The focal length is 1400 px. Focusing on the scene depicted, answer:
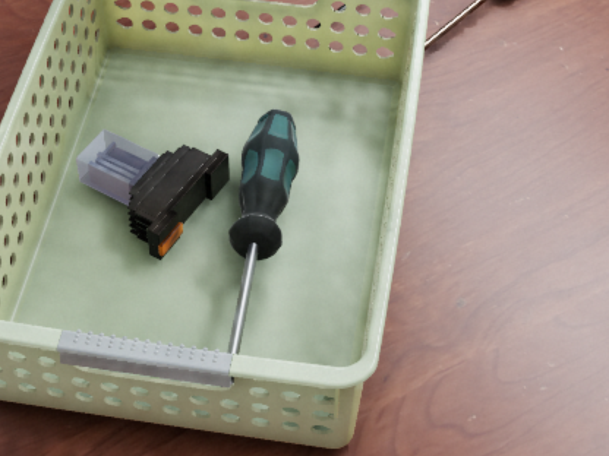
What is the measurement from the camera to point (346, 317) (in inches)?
29.68

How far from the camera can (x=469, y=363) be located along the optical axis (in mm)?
741

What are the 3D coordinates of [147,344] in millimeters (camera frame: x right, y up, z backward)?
(-72, -53, -643)

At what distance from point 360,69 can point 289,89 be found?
4.7 cm

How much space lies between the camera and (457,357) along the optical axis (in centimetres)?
74.4

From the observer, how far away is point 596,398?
0.729m

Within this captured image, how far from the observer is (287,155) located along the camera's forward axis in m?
0.788

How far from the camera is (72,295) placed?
29.92 inches

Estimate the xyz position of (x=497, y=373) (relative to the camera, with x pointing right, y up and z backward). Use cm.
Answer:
(10.1, -7.6, -73.8)

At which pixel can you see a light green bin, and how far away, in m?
(116,306), 0.756 m

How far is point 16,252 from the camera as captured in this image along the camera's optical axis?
754 mm

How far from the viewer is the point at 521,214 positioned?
807mm
